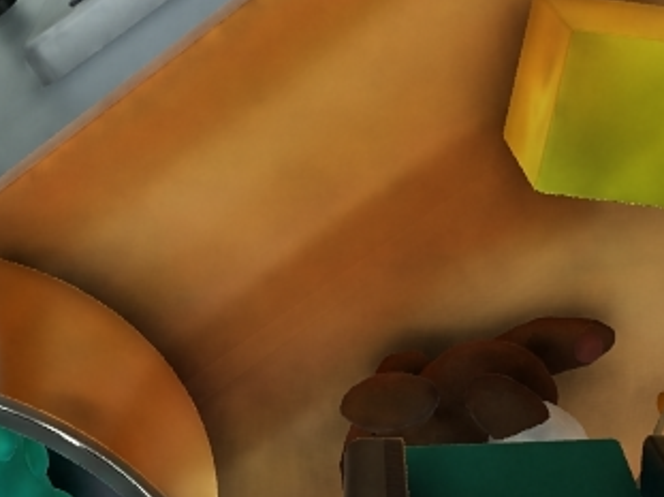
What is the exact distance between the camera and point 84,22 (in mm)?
355

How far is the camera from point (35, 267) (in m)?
0.26

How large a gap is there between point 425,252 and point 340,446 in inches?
1.88

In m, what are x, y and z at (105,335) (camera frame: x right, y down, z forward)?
(-0.043, 0.017, 0.252)

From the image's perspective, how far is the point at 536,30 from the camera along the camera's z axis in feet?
0.79

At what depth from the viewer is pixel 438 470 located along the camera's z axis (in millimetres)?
167

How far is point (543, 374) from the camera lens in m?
0.26

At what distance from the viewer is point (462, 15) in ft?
0.82

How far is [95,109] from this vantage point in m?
0.26

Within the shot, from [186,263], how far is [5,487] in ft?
0.18

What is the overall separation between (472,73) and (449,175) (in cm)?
2.1

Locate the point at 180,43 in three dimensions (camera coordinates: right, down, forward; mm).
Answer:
(-29, -39, 254)

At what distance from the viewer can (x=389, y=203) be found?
0.26m

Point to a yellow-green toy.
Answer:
(618, 131)
